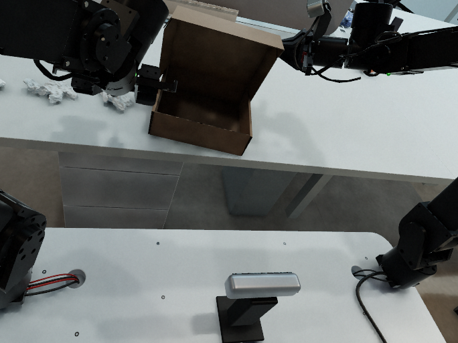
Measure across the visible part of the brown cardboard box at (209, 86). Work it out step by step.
Actual span ≈ 24.7 cm
Endpoints: (192, 145), (229, 20)
Apparent span = sqrt((229 - 192)^2 + (145 - 20)^2) = 130 px
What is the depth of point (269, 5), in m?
1.138
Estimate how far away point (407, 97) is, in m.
1.102
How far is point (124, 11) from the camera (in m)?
0.332
